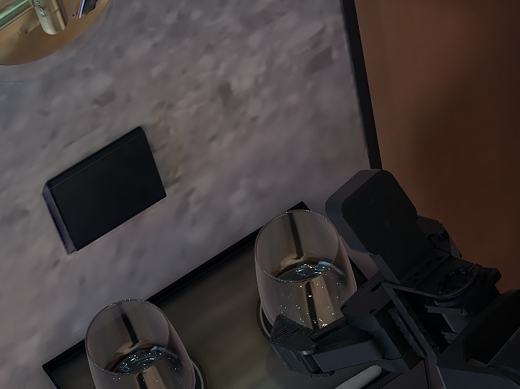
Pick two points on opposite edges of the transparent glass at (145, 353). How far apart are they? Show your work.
True size: about 8.0 cm
Edge pixels: (86, 353), (187, 353)
Apparent size = 187 - 86 = 101 px
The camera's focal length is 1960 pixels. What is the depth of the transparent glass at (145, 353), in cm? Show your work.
Depth = focal length * true size / apparent size = 1960 * 8.0 / 101 = 155.2 cm
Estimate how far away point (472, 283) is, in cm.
131.9
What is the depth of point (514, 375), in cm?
122.6
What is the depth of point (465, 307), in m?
1.311
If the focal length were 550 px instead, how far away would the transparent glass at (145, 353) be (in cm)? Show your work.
Depth = focal length * true size / apparent size = 550 * 8.0 / 101 = 43.6 cm
